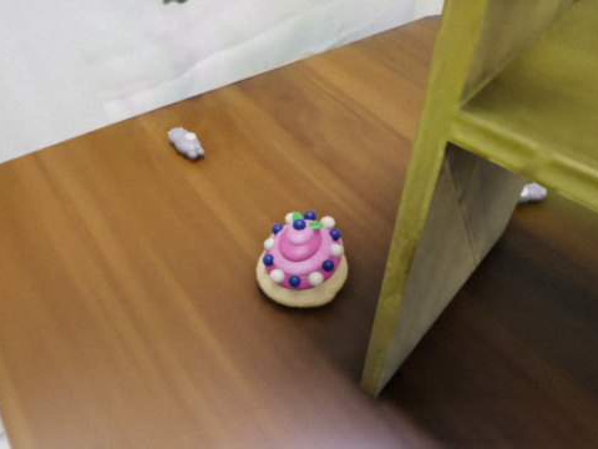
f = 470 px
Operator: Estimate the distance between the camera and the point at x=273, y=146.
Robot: 0.360 meters, roughly.
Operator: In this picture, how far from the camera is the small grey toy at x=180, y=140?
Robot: The small grey toy at x=180, y=140 sits about 0.347 meters away.
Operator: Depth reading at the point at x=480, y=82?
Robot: About 0.110 meters.
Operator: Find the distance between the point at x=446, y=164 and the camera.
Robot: Roughly 0.122 meters from the viewpoint.
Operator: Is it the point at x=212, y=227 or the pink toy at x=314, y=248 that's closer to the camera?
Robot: The pink toy at x=314, y=248, I think.
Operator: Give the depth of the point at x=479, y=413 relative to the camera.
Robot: 0.224 meters.
